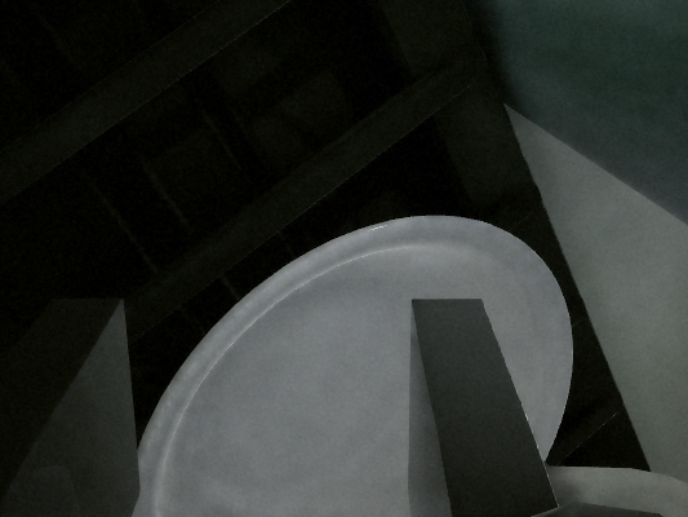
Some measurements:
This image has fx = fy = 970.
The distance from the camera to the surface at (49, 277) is 12in.
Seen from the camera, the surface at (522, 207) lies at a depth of 12in.
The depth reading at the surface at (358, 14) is 11in.
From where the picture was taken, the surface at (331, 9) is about 11in away.
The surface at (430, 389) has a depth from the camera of 3in.
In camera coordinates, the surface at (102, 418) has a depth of 3in.
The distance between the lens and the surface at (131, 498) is 4in.
